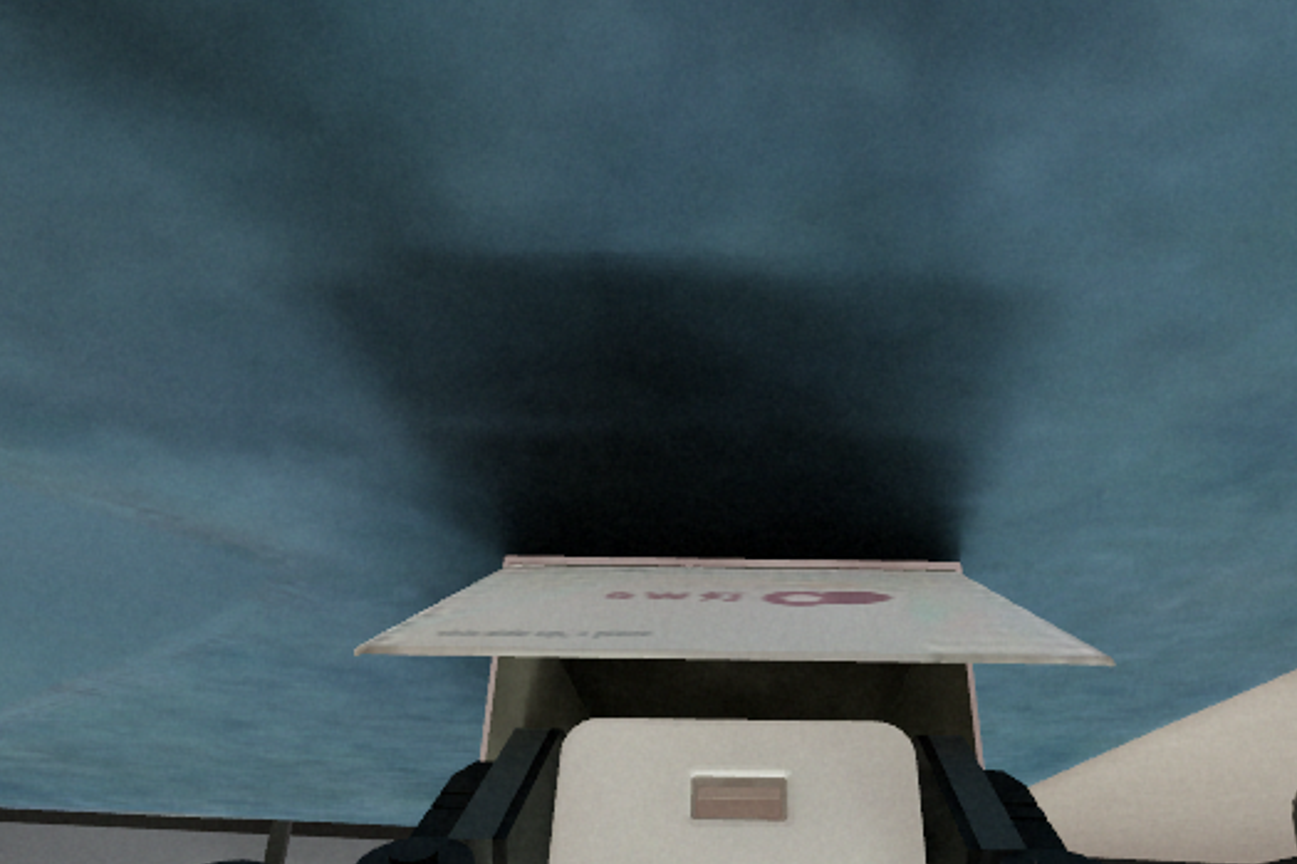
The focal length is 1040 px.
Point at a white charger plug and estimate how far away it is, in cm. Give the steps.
Location: (798, 842)
Edges: (550, 847), (925, 851)
Span in the image = √((925 - 550)² + (851 - 847)²) = 375 px
True span ≈ 5.0 cm
Depth = focal length · true span / span in the image = 1040 · 5.0 / 375 = 13.9 cm
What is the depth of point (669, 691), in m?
0.323
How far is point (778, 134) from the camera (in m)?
0.120
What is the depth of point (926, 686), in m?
0.269
